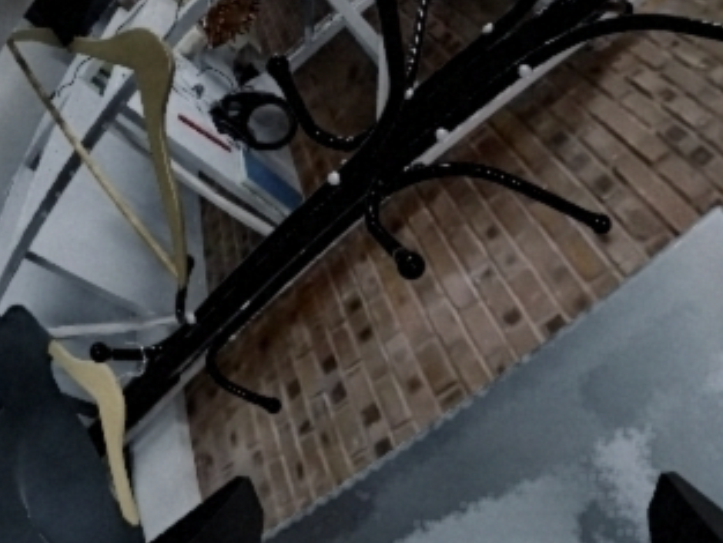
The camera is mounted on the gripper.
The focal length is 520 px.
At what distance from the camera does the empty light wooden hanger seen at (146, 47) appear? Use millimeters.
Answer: Approx. 506 mm
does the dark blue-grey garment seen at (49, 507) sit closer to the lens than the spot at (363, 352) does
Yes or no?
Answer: Yes
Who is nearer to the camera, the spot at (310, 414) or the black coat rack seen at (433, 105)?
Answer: The black coat rack seen at (433, 105)
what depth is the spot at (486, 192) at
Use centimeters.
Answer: Approx. 109.1 cm
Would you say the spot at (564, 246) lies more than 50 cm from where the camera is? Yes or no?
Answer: Yes
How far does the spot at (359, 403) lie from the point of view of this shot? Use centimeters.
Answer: Approx. 108.0 cm
